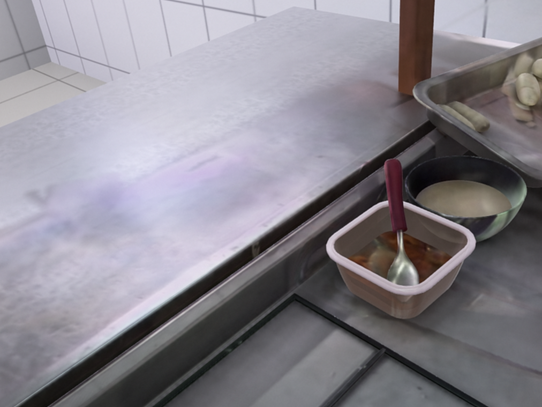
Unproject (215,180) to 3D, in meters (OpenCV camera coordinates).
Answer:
(-0.064, -0.026, 0.668)

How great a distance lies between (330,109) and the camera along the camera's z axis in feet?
2.589

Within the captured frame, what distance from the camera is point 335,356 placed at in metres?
0.498

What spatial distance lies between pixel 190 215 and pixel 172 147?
0.535 feet

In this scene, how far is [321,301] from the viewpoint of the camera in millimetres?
555

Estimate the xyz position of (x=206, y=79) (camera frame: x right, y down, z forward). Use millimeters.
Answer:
(-102, -196, 924)

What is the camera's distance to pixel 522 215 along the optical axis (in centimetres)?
63.0

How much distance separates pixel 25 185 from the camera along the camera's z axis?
0.705 metres

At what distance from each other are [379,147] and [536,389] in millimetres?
328

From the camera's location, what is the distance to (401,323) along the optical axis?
0.522m

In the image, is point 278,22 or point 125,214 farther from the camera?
point 278,22

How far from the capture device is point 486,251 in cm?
58.9

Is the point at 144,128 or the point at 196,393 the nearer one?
the point at 196,393

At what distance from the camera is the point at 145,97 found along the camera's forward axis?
891 millimetres

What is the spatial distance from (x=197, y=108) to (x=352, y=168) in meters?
0.284

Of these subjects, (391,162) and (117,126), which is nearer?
(391,162)

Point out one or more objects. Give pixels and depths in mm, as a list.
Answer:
- dark round bowl (447,183): 647 mm
- spoon (397,272): 536 mm

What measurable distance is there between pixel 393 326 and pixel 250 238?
0.158 m
